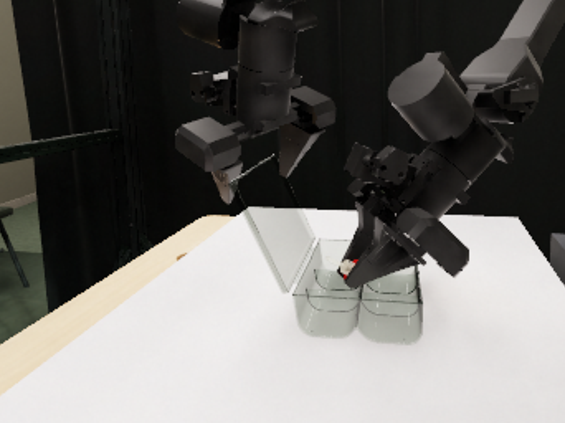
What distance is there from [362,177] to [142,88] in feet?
5.191

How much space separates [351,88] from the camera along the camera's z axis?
5.513ft

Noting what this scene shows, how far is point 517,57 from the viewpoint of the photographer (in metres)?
0.513

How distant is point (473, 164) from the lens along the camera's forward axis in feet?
1.652

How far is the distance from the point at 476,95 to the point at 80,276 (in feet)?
5.515

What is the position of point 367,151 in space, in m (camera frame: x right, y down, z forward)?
(0.079, -0.061, 0.490)

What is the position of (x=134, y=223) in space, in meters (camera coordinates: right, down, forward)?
(-0.516, 0.030, 1.790)

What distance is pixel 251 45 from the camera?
18.70 inches

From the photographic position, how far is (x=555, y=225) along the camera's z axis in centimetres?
162.4

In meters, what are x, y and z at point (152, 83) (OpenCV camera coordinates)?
(-0.493, -0.491, 1.886)

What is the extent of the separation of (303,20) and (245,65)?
0.240 ft

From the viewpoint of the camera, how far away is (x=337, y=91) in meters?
1.649

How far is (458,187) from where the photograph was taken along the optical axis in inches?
20.03

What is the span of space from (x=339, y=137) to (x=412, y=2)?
0.516 metres

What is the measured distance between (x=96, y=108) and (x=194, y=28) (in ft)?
4.801

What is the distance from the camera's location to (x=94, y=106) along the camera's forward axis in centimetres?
183.4

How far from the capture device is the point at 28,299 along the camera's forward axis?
217.4cm
